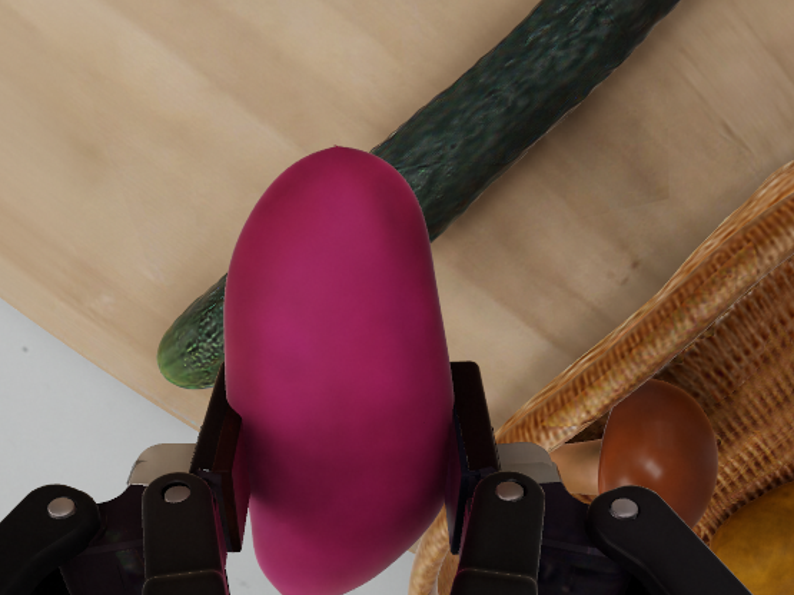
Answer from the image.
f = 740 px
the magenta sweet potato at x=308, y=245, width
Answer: Roughly 4.3 centimetres
